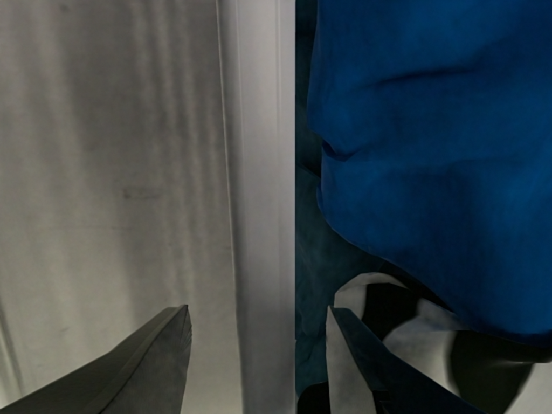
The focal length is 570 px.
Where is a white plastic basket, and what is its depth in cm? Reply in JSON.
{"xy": [270, 154], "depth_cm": 10.3}
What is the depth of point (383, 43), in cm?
11.0
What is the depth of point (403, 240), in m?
0.142
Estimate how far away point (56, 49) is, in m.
0.183
